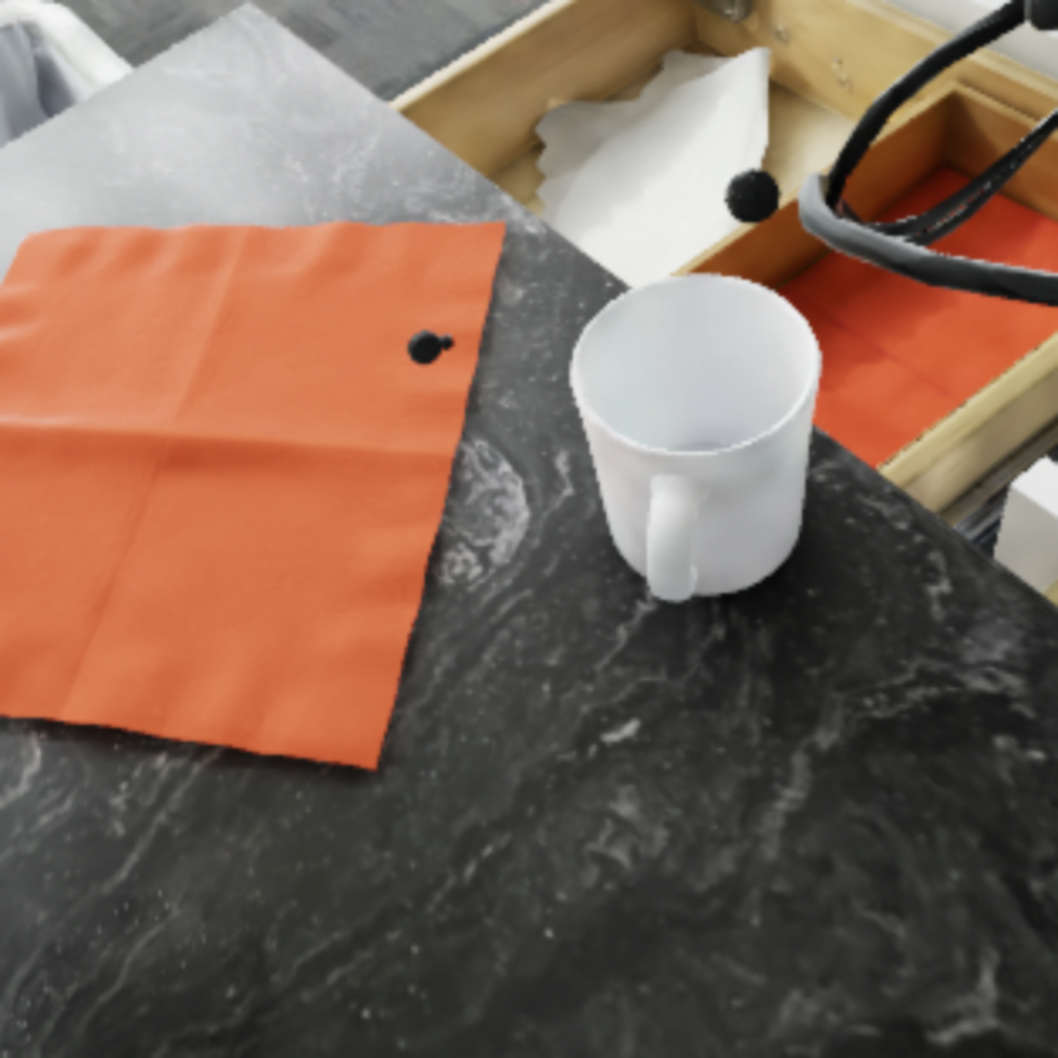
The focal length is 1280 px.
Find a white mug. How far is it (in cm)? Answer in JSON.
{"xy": [678, 500], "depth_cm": 36.4}
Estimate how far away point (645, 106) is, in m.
0.81
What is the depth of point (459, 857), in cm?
39.4
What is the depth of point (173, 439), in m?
0.52
